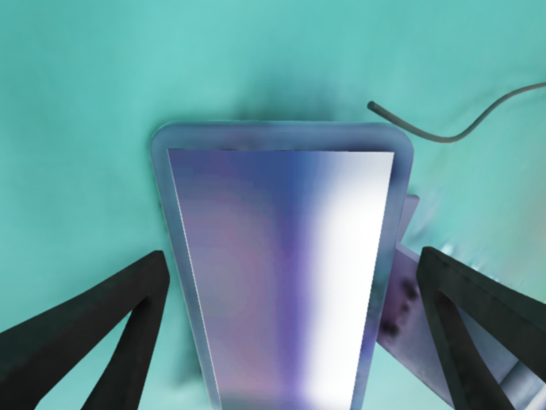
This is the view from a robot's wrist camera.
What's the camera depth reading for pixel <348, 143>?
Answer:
96 millimetres
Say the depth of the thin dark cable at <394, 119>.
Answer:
111 millimetres
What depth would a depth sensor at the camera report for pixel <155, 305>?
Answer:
110 millimetres
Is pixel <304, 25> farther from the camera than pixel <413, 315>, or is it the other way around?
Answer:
pixel <413, 315>
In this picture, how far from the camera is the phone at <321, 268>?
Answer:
124 millimetres
